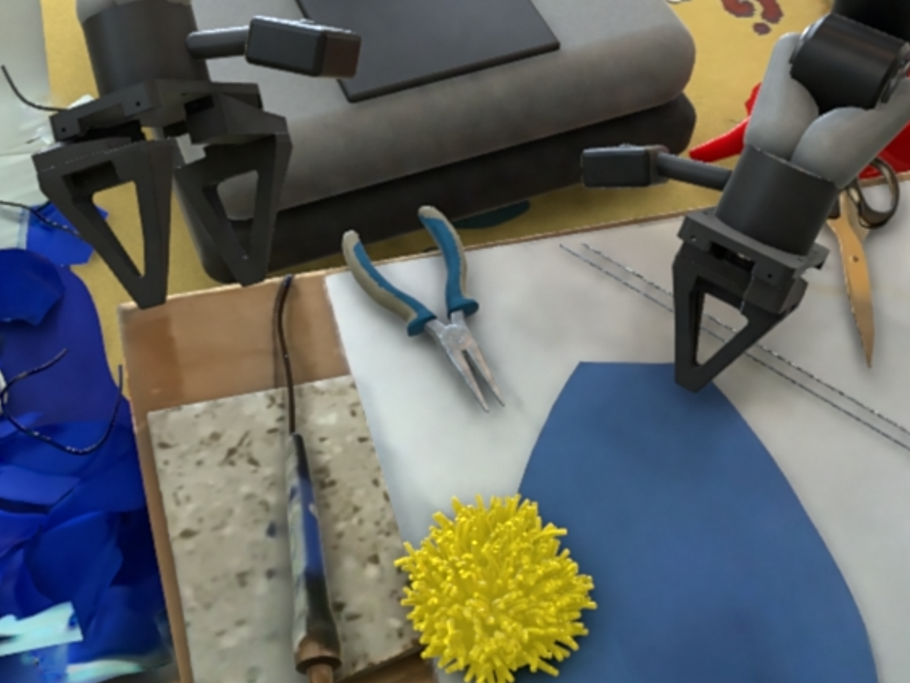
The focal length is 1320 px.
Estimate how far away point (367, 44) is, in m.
1.152
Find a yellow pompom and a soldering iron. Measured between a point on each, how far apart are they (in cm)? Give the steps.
Yellow pompom: at (471, 609), depth ≈ 67.0 cm
Soldering iron: at (313, 664), depth ≈ 65.5 cm
Gap in the image plane ≈ 8.3 cm
Depth gap = 67.0 - 65.5 = 1.5 cm
Distance = √(gap in the image plane² + depth gap²) = √(8.3² + 1.5²) = 8.4 cm
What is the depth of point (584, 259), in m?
0.855
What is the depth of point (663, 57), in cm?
117.7
